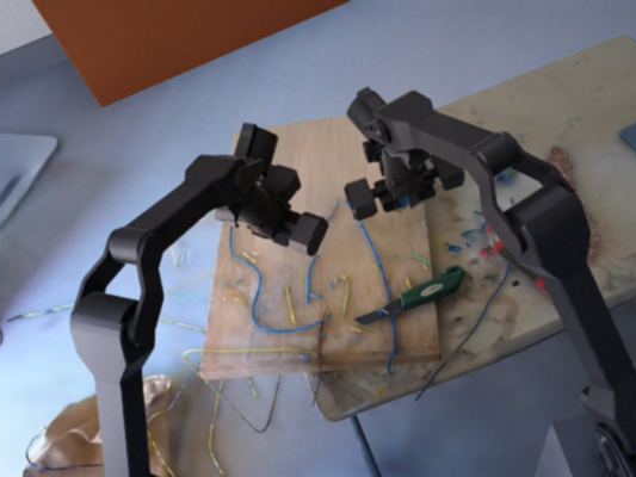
Query: Distance of the point at column 464, row 302 from the lens in metres?
Result: Around 0.95m.
Query: Let me know the depth of the point at column 67, row 401. (in metres)
Result: 1.52m.
Query: What is the direct line distance between the point at column 22, row 323 and the green utility knife at column 432, row 292 in metres?
Result: Around 1.32m.
Query: Is it more than 2m from the camera to the green utility knife at column 432, row 292?
Result: nope
